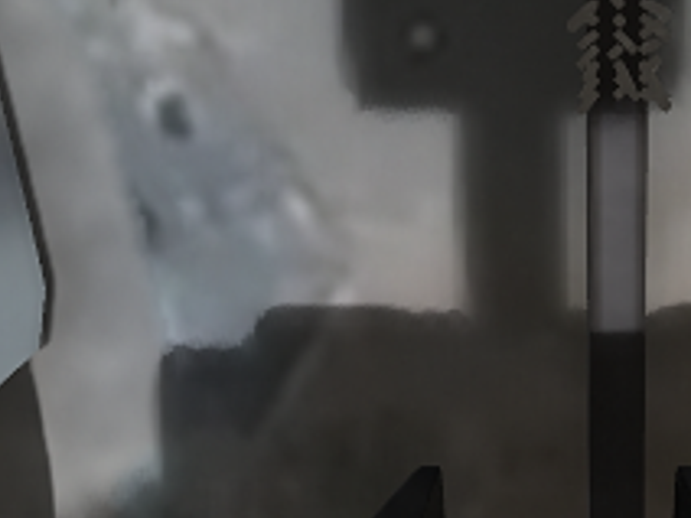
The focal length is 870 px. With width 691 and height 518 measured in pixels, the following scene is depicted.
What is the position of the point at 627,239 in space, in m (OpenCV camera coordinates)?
(0.036, -0.002, 0.105)

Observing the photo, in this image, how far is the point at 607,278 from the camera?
10.7cm

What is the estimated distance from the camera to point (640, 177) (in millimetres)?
103

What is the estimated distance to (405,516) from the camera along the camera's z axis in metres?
0.10

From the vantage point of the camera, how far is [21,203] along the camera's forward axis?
0.13m

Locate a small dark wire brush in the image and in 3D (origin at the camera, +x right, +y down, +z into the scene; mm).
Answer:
[617, 288], at (35, 4, 107)

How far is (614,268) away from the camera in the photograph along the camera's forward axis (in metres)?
0.11

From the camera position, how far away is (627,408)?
0.11 m

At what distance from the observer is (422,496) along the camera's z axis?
4.00 inches

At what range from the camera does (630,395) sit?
11.1 cm
